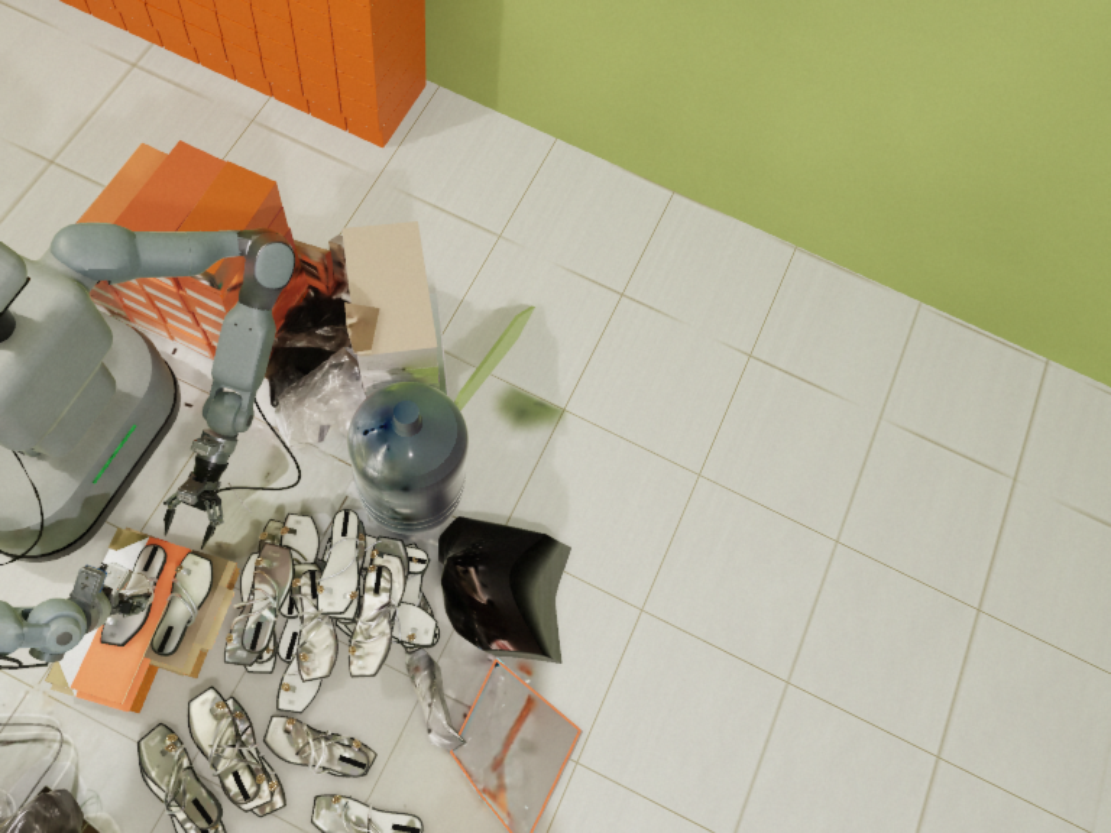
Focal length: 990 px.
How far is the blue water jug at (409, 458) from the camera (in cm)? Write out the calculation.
Physical span ≈ 25.6 cm
Edge pixels: (350, 458), (467, 458)
Span in pixels = 467 − 350 = 117 px
Distance from the camera = focal length × physical span ÷ span in pixels = 990 × 25.6 ÷ 117 = 216.6 cm
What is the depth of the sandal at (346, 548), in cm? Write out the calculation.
Physical span ≈ 24.4 cm
Edge pixels: (331, 614), (355, 512)
Span in pixels = √((355 − 331)² + (614 − 512)²) = 105 px
Distance from the camera = focal length × physical span ÷ span in pixels = 990 × 24.4 ÷ 105 = 230.1 cm
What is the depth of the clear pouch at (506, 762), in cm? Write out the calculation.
Physical span ≈ 27.4 cm
Edge pixels: (485, 804), (541, 694)
Span in pixels = √((541 − 485)² + (804 − 694)²) = 123 px
Distance from the camera = focal length × physical span ÷ span in pixels = 990 × 27.4 ÷ 123 = 220.5 cm
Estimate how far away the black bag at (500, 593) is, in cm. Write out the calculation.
Physical span ≈ 31.4 cm
Edge pixels: (496, 656), (506, 525)
Span in pixels = √((506 − 496)² + (656 − 525)²) = 131 px
Distance from the camera = focal length × physical span ÷ span in pixels = 990 × 31.4 ÷ 131 = 237.3 cm
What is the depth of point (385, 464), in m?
2.123
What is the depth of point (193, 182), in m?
2.158
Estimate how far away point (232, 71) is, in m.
2.906
